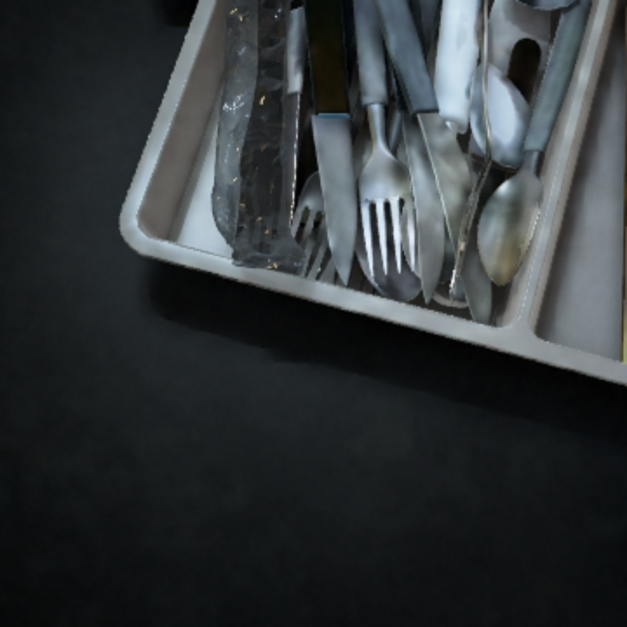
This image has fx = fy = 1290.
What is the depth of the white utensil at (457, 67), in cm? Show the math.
True size ≈ 2.1 cm
Edge pixels: (435, 65), (477, 69)
Apparent size = √((477 − 435)² + (69 − 65)²) = 42 px
Distance from the camera = focal length × true size / apparent size = 1290 × 2.1 / 42 = 64.5 cm
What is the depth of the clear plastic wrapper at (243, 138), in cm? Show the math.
True size ≈ 3.4 cm
Edge pixels: (216, 140), (289, 136)
Apparent size = √((289 − 216)² + (140 − 136)²) = 73 px
Distance from the camera = focal length × true size / apparent size = 1290 × 3.4 / 73 = 60.1 cm
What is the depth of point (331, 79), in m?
0.626
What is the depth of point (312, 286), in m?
0.583
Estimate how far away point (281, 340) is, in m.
0.624
